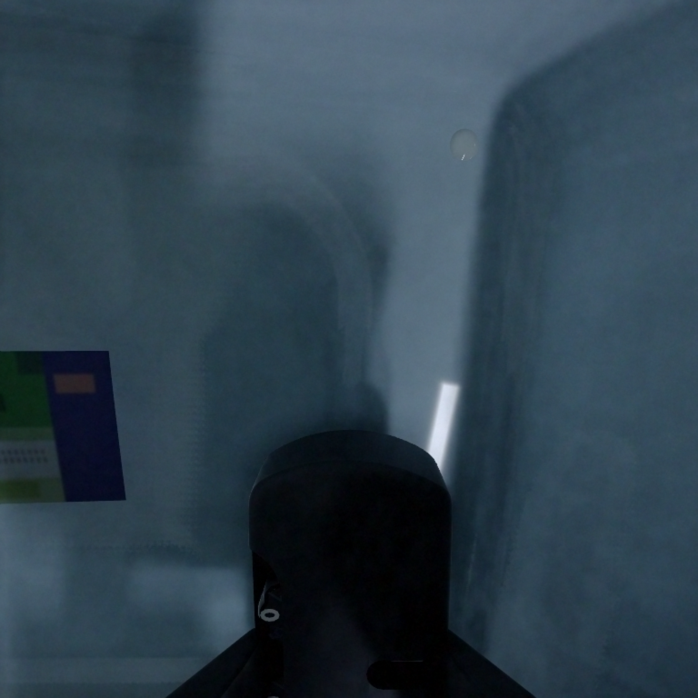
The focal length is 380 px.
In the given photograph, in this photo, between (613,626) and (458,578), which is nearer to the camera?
(613,626)

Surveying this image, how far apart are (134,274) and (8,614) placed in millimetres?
89

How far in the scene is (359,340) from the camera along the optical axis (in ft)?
0.282

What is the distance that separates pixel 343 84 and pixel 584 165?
0.048 m

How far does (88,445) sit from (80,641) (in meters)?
0.053

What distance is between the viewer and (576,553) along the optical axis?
69 millimetres

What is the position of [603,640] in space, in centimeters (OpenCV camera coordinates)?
(4.1, 4.7, 6.2)

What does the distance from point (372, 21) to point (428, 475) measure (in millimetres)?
75

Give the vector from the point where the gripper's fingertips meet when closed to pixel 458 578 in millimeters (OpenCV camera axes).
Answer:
(27, -1, 25)

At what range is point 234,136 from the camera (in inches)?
3.03

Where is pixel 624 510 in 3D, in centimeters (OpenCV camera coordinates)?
(4.3, 2.5, 6.0)

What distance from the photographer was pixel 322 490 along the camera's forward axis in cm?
5.6

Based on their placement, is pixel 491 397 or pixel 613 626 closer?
pixel 613 626

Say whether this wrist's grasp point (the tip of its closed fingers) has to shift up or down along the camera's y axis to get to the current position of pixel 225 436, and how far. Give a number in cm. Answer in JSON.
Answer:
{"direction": "up", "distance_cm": 3.8}

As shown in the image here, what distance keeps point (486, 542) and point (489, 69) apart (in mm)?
101

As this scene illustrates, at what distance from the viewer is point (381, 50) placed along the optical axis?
71 millimetres

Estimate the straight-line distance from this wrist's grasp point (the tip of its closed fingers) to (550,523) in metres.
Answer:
0.046

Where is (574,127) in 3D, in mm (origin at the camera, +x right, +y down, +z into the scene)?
(41, -41, 70)

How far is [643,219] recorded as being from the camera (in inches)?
2.34

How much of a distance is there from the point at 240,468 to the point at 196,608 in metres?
0.039

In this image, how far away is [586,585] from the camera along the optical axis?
0.066 m

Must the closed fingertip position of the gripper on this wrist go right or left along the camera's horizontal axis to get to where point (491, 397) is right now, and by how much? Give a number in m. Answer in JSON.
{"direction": "right", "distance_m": 0.033}

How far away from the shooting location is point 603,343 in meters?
0.065

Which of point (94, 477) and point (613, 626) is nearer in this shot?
point (613, 626)

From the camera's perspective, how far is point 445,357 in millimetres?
87
